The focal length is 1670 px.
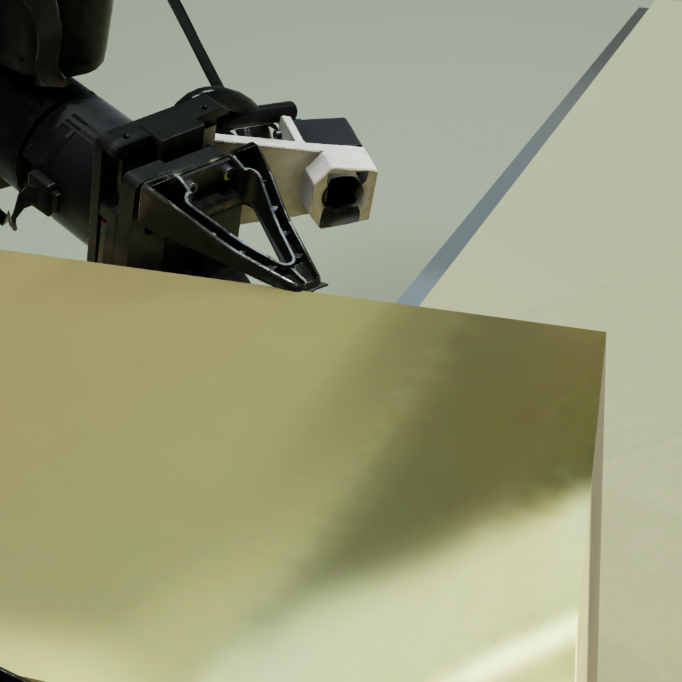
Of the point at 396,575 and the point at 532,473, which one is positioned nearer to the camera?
the point at 396,575

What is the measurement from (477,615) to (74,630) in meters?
0.122

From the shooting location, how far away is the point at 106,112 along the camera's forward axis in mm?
744

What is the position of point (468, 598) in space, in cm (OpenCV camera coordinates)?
(3.9, 7.9, 51.1)

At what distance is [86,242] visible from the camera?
2.415ft

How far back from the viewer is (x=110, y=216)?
0.699m

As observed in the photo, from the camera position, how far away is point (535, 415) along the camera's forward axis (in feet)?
1.935

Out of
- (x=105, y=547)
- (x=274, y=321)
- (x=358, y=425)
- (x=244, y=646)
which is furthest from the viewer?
(x=274, y=321)

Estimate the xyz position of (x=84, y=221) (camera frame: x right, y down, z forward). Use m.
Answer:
(-0.111, -0.052, 0.725)

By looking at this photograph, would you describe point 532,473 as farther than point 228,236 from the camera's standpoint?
No

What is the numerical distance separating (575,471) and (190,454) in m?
0.133

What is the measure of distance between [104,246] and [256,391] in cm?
13.3

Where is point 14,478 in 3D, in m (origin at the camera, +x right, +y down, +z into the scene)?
(-0.112, 0.047, 0.577)

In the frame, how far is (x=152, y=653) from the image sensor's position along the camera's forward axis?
49.9 centimetres

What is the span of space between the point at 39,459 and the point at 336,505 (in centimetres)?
11.0

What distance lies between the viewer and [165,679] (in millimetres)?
489

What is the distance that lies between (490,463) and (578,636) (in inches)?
3.06

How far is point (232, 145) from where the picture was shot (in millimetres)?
749

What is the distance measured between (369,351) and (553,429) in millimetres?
85

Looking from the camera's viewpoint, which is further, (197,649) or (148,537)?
(148,537)

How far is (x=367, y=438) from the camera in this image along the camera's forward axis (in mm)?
584

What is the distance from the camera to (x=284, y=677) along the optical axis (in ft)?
1.597

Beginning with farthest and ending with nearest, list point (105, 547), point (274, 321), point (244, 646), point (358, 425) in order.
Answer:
1. point (274, 321)
2. point (358, 425)
3. point (105, 547)
4. point (244, 646)
